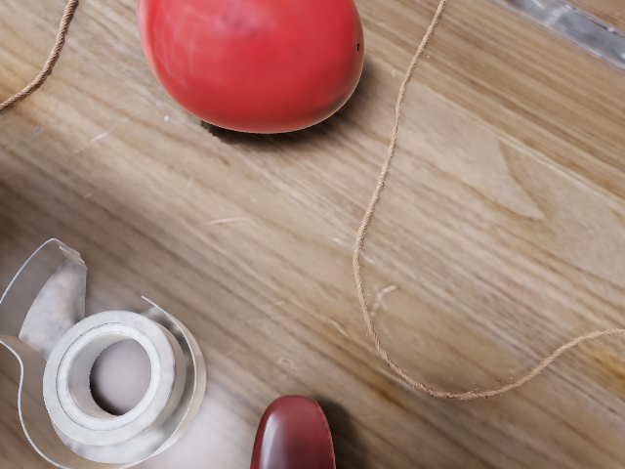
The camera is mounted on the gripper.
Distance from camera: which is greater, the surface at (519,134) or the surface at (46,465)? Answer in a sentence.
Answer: Measured from the camera, the farther of the surface at (519,134) and the surface at (46,465) is the surface at (519,134).
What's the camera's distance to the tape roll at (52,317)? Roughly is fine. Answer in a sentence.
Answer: From the look of it, the tape roll at (52,317) is 0.19 metres from the camera.
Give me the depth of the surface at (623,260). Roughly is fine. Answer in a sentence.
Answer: From where the picture was taken, the surface at (623,260) is about 0.21 metres away.
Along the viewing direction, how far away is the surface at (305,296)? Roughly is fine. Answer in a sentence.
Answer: The estimated depth of the surface at (305,296) from the camera is 0.20 metres.
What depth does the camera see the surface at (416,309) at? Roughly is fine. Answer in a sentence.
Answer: From the viewpoint of this photo, the surface at (416,309) is 0.20 metres away.
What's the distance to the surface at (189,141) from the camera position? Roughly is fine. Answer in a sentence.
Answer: Measured from the camera, the surface at (189,141) is 0.22 metres away.
